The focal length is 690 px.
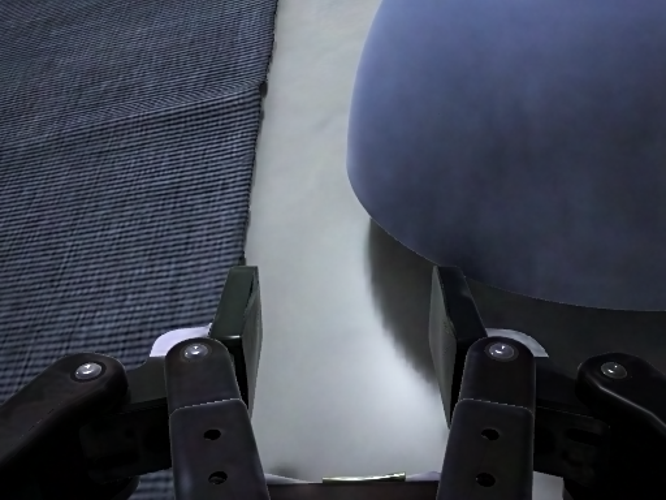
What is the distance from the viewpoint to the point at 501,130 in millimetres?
151

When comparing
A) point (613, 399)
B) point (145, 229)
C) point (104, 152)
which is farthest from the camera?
point (104, 152)

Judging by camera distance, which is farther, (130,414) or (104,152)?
(104,152)

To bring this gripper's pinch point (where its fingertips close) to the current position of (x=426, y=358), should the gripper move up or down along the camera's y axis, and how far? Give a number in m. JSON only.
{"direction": "down", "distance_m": 0.019}

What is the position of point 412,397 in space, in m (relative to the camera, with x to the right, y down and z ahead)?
(0.022, 0.040, 0.188)

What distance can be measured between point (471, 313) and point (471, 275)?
25 mm

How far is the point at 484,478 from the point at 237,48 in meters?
0.286

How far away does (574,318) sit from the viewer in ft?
0.634

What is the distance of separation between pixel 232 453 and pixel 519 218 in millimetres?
89

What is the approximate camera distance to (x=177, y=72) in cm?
33.5

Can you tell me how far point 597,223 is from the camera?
14.8 cm

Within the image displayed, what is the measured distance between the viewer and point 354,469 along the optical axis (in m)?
0.178

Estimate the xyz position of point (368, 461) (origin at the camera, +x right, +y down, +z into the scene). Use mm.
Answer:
(9, 55, 178)

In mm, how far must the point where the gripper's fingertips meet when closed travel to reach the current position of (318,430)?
41

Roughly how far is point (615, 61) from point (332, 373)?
0.364 ft

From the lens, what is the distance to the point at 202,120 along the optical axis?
0.982ft

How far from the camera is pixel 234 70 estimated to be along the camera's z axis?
32.4 centimetres

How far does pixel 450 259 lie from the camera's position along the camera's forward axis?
0.171 m

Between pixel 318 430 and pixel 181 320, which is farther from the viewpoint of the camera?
pixel 181 320

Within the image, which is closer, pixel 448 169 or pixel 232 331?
pixel 232 331

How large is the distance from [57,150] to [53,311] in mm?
102

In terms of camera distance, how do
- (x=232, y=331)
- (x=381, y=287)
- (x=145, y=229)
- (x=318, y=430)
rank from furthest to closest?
(x=145, y=229) > (x=381, y=287) > (x=318, y=430) > (x=232, y=331)

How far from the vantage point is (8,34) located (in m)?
0.415

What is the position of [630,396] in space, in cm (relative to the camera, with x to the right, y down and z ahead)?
(4.9, 2.4, 11.5)

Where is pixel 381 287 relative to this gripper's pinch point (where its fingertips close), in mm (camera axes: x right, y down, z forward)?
(12, 0, 43)

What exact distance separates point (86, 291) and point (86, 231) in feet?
0.108

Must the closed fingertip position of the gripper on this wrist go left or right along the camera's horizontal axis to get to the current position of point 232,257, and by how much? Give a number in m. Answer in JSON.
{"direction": "left", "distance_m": 0.038}
